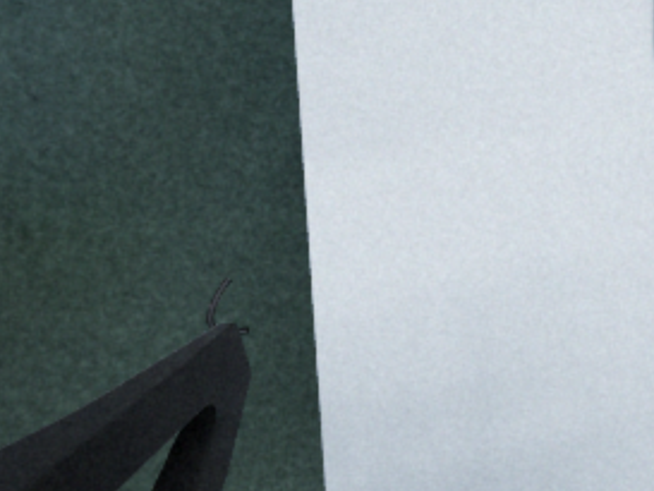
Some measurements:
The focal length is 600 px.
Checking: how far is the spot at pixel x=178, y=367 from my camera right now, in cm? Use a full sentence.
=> Looking through the camera, the spot at pixel x=178, y=367 is about 10.4 cm away.
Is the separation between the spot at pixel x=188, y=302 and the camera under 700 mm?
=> no
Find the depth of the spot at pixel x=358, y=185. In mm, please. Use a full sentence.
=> Relative to the camera, the spot at pixel x=358, y=185 sits at a depth of 234 mm.
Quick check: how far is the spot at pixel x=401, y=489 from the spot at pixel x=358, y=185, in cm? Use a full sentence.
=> The distance from the spot at pixel x=401, y=489 to the spot at pixel x=358, y=185 is 11.9 cm.
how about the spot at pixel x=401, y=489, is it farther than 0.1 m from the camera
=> yes
